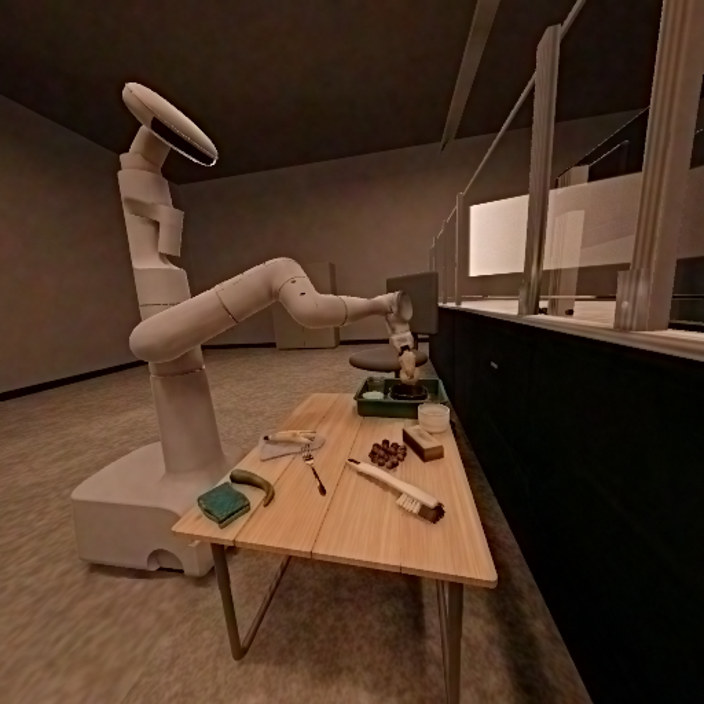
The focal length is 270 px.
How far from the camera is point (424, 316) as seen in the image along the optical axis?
5.545 feet

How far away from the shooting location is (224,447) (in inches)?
43.76

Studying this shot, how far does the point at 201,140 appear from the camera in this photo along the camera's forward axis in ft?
2.472

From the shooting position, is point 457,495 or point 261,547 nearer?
point 261,547

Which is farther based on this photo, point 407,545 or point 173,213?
point 173,213

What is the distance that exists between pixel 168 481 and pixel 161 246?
2.453 ft

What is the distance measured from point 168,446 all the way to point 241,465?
0.322 metres

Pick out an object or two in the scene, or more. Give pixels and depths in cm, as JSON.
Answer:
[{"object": "off-white cup", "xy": [428, 417], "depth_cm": 81.9}, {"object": "dark purple grapes", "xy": [381, 461], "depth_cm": 67.7}, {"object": "grey blue cloth", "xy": [277, 451], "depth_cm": 77.1}, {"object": "green chili pepper", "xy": [266, 487], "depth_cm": 60.7}, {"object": "teal sponge", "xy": [227, 502], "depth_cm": 56.3}]

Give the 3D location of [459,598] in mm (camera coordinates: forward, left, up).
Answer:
(471, -192, -438)

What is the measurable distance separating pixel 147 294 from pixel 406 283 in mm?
1403

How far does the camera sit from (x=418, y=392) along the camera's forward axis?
1068 mm

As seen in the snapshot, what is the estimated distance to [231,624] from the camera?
620 mm

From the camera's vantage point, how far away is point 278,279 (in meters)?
0.723

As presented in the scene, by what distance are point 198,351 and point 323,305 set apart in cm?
48.7

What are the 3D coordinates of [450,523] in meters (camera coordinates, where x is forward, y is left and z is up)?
(0.502, -0.186, -0.324)

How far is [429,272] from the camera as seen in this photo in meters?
1.610

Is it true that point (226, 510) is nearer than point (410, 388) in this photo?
Yes

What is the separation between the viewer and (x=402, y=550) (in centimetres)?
45.3
